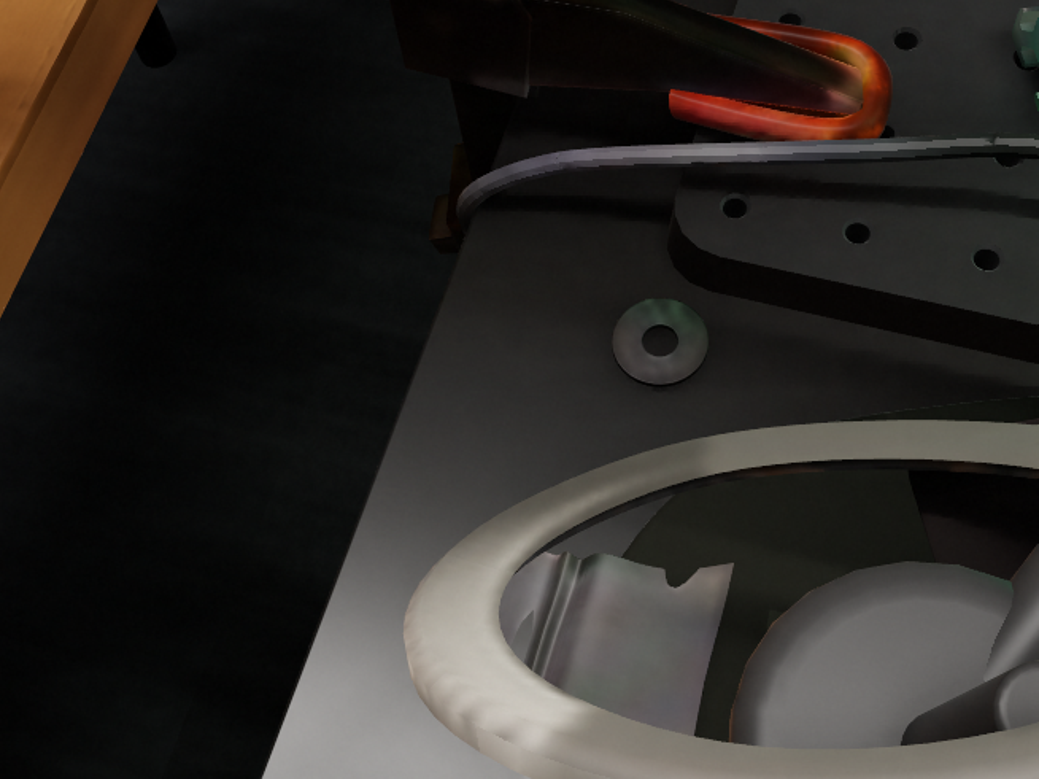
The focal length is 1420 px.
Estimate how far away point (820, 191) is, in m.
0.297
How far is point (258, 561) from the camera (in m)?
1.199
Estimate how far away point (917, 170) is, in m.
0.296
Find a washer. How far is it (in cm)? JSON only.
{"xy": [636, 326], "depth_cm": 30.0}
